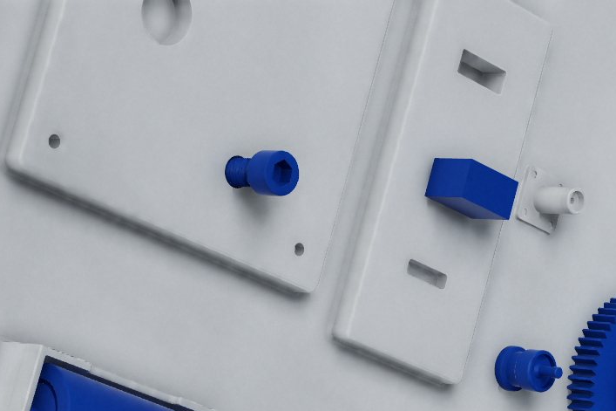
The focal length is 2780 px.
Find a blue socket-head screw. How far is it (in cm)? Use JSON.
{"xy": [263, 180], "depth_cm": 76.1}
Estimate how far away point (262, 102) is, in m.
0.782
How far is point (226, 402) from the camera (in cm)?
79.2
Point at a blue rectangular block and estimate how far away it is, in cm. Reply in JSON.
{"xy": [463, 181], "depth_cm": 81.8}
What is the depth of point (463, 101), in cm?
83.7
